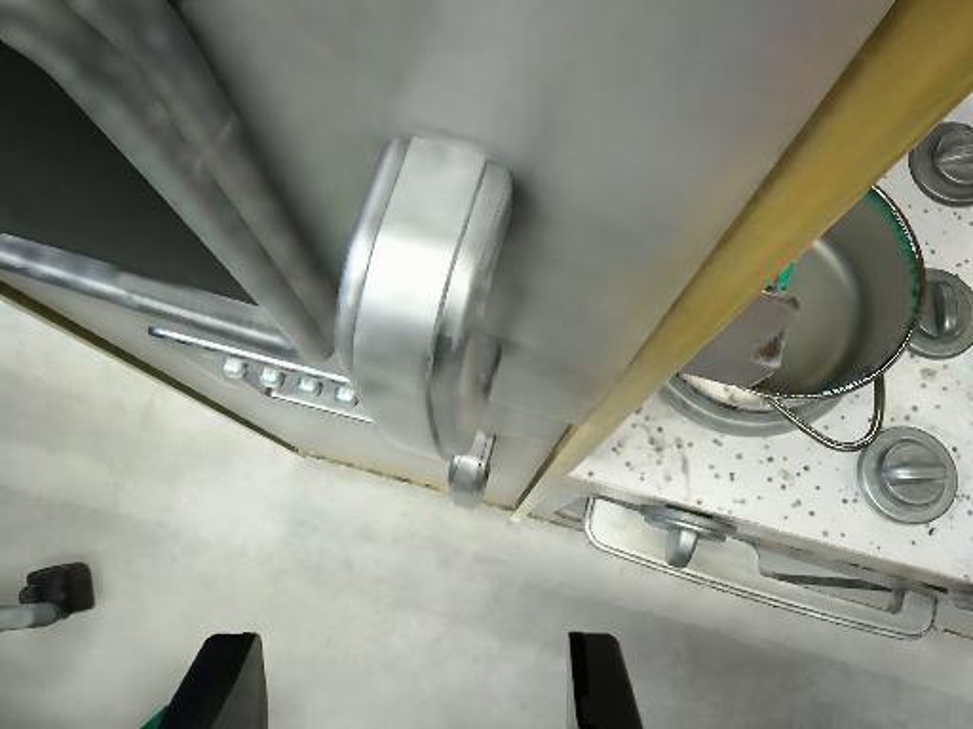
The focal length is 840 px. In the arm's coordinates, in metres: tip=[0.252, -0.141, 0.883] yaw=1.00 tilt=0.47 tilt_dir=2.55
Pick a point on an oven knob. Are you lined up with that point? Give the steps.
Oven knob: at (679, 553)
Spot straight below the gripper: (473, 569)
Error right in the picture ≈ 0.124 m
Error up in the picture ≈ 0.018 m
Picture right, in the arm's axes = (cos(yaw), sin(yaw)) = (cos(1.00), sin(1.00)) = (0.540, 0.841)
Picture up, in the arm's axes = (-sin(yaw), cos(yaw)) = (-0.841, 0.540)
Move = error right × picture right + error up × picture up = 0.124 × (0.540, 0.841) + 0.018 × (-0.841, 0.540) = (0.052, 0.114) m
New position = tip + move = (0.252, -0.141) + (0.052, 0.114) = (0.304, -0.027) m
Distance to move = √(0.052² + 0.114²) = 0.125 m
Lined up (within 0.02 m)? 0.125 ≥ 0.02, so no
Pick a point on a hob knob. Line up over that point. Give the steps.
Hob knob: at (915, 486)
Spot straight below the gripper: (473, 569)
Error right in the picture ≈ 0.240 m
Error up in the picture ≈ 0.052 m
Picture right, in the arm's axes = (cos(yaw), sin(yaw)) = (cos(1.00), sin(1.00)) = (0.540, 0.841)
Picture up, in the arm's axes = (-sin(yaw), cos(yaw)) = (-0.841, 0.540)
Move = error right × picture right + error up × picture up = 0.240 × (0.540, 0.841) + 0.052 × (-0.841, 0.540) = (0.086, 0.230) m
New position = tip + move = (0.252, -0.141) + (0.086, 0.230) = (0.338, 0.089) m
Distance to move = √(0.086² + 0.230²) = 0.246 m
Lined up before moving (within 0.02 m)? 0.246 ≥ 0.02, so no
